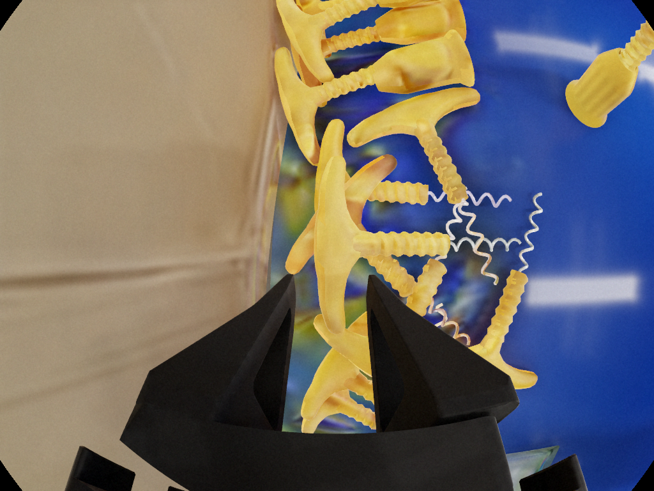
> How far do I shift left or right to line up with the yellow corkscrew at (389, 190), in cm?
3.0 cm right.
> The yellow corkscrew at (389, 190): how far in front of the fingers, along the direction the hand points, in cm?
4.0 cm.
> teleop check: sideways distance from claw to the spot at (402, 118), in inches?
1.4 in right.
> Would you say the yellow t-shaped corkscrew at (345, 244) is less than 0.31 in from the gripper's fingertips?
Nope.
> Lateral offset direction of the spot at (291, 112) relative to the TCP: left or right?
Left.
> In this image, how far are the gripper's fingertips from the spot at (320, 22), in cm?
14.8 cm.
